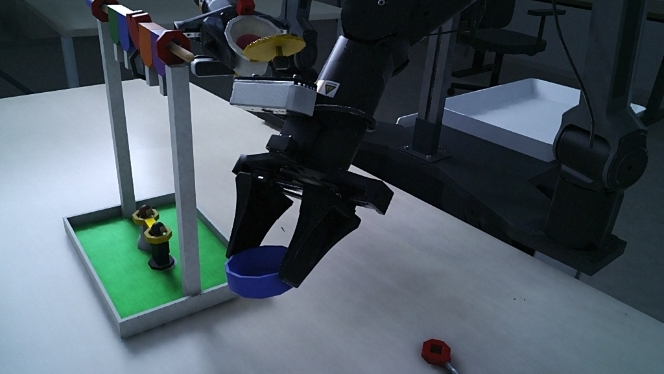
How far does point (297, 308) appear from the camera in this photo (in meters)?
0.608

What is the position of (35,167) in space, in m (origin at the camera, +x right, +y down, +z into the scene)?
(-0.478, -0.032, 0.875)

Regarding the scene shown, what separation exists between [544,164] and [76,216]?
793mm

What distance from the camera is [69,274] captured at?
2.083 ft

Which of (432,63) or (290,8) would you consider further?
(290,8)

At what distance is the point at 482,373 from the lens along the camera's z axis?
538 millimetres

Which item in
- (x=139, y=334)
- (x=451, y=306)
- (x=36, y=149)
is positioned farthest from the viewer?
(x=36, y=149)

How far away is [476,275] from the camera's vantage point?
68.5 centimetres

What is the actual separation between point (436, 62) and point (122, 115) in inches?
19.38

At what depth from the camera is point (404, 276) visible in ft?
2.212

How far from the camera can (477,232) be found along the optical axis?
2.556 ft

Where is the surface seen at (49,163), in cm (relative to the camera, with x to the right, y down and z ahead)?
(-46.3, -3.9, 89.1)

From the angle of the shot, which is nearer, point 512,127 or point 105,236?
point 105,236

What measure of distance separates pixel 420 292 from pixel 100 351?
0.353 m

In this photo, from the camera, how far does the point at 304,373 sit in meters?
0.524

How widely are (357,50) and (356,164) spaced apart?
0.571m

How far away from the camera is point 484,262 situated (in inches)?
28.04
